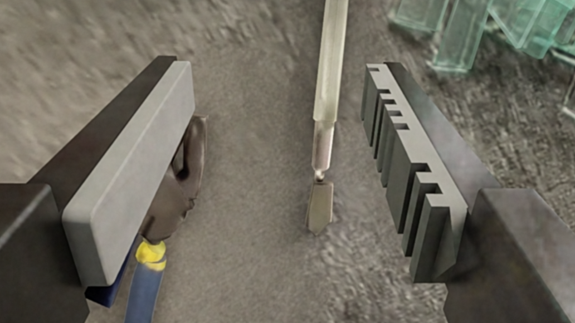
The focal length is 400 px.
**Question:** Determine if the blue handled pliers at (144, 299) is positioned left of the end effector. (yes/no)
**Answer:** Yes

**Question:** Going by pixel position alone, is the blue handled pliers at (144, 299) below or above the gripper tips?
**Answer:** Below

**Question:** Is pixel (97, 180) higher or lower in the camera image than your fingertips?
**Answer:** Lower

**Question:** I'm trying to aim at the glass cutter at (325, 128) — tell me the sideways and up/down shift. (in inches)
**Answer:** Right: 0.7 inches, down: 2.5 inches

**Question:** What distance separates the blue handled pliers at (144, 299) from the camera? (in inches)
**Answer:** ~7.3 inches

